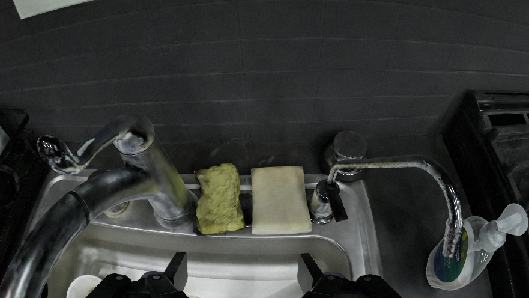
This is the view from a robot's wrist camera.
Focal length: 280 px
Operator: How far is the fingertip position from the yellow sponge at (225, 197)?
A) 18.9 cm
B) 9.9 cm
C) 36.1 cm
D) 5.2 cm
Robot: A
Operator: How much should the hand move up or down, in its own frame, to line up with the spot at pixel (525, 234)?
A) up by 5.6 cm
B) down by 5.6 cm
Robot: B
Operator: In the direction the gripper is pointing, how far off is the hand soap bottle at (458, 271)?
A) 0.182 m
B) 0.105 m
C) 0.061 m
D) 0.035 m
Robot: D
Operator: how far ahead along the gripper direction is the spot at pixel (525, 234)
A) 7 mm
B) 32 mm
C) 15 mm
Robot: B
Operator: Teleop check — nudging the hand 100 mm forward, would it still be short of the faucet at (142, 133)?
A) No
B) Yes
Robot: A
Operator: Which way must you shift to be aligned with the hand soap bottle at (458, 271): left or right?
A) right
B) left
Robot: A
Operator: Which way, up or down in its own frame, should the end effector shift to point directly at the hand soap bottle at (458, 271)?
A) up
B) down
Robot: B
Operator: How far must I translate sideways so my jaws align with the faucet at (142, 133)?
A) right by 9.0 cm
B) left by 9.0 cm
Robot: B
